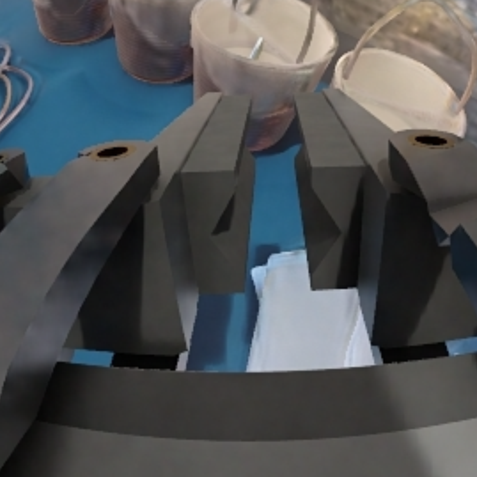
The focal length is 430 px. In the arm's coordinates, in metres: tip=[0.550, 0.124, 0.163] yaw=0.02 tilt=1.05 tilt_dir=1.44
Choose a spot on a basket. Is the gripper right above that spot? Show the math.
Basket: at (284, 59)
Spot straight below the gripper: (224, 283)
Offset right in the image ~ 0.025 m
Offset up in the image ~ 0.129 m
Image right, in the arm's axes = (cos(yaw), sin(yaw)) = (cos(0.02), sin(0.02)) = (1.000, 0.020)
Image up, in the arm's axes = (-sin(yaw), cos(yaw)) = (-0.020, 1.000)
Move = offset right * image right + offset up * image up = 0.025 * (1.000, 0.020) + 0.129 * (-0.020, 1.000) = (0.022, 0.130) m
New position = tip + move = (0.550, 0.124) + (0.022, 0.130) = (0.572, 0.254) m
Distance to move = sqrt(0.022**2 + 0.130**2) = 0.132 m
Lined up (within 0.02 m)? 0.132 >= 0.02, so no
